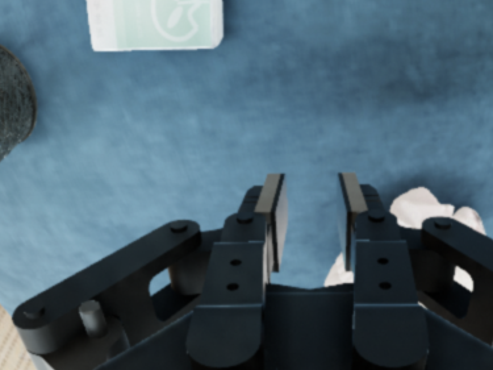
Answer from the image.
Q: Is the black mesh pen holder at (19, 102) positioned to the left or right of the gripper in this frame?
A. right
B. left
A: B. left
Q: Is the surface at (162, 9) positioned to the left or right of the gripper in this frame?
A. right
B. left
A: B. left
Q: 0.14 m forward along the gripper axis — would that still leave it short of the surface at (162, 9)?
A. No
B. Yes
A: A. No
Q: From the tips of the fingers, how far forward along the approach axis is the black mesh pen holder?
A. 0.079 m
B. 0.046 m
A: A. 0.079 m
